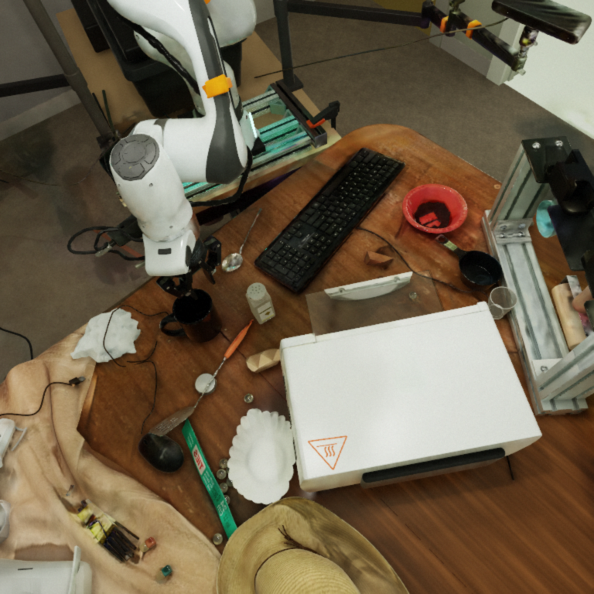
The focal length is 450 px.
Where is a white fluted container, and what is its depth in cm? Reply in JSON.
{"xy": [264, 473], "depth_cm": 83.7}
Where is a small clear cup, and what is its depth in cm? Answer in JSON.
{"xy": [499, 295], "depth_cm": 94.1}
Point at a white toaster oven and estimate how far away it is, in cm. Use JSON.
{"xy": [397, 367], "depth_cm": 70.6}
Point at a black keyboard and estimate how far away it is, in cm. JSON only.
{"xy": [346, 205], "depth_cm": 110.8}
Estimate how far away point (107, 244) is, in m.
0.750
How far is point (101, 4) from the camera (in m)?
1.276
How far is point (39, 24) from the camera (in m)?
1.029
